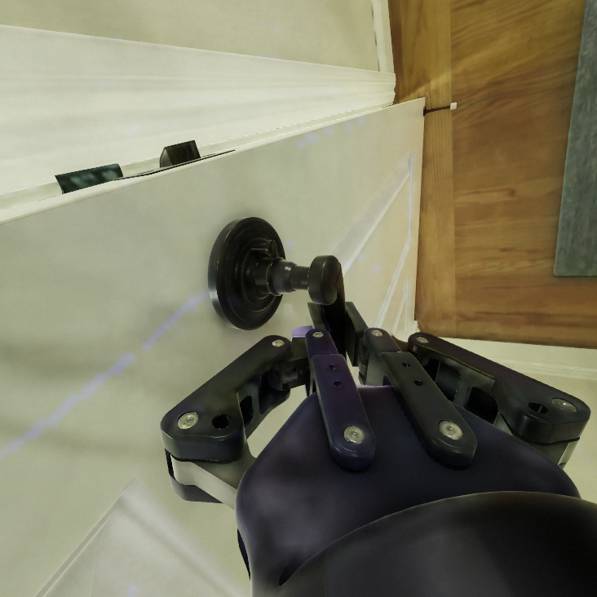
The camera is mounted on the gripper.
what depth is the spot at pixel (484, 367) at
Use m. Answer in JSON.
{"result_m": 0.104}
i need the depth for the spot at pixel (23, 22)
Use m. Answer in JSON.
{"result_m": 0.140}
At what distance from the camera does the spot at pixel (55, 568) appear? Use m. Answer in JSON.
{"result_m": 0.092}
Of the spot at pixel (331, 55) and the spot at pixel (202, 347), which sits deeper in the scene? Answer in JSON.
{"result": "spot at pixel (331, 55)"}
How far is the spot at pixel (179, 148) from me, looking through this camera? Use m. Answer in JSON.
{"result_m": 0.127}
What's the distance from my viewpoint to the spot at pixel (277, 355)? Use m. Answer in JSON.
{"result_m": 0.110}
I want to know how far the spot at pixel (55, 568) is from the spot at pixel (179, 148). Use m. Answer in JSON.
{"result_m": 0.164}
